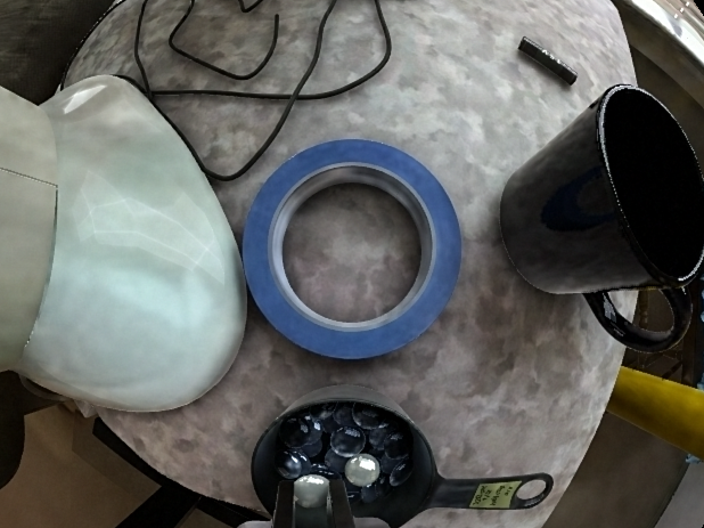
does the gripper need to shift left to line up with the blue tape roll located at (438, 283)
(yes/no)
No.
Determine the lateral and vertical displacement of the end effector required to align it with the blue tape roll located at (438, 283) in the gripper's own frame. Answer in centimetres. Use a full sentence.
Move the gripper 5.9 cm to the right and 9.4 cm up.
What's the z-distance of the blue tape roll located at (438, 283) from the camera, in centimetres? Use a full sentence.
The depth at the blue tape roll located at (438, 283) is 14.2 cm.
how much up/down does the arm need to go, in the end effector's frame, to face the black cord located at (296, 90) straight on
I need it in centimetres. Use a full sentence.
From the hand camera's perspective, the black cord located at (296, 90) is offset from the gripper centerline by 21.2 cm up.
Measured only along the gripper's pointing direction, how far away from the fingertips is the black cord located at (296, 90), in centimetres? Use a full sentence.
Depth-wise, along the approach, the black cord located at (296, 90) lies in front of the fingers by 4.3 cm.
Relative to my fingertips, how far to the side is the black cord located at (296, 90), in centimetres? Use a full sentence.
Lining my fingers up with the black cord located at (296, 90) takes a sideways move of 0.8 cm to the left.
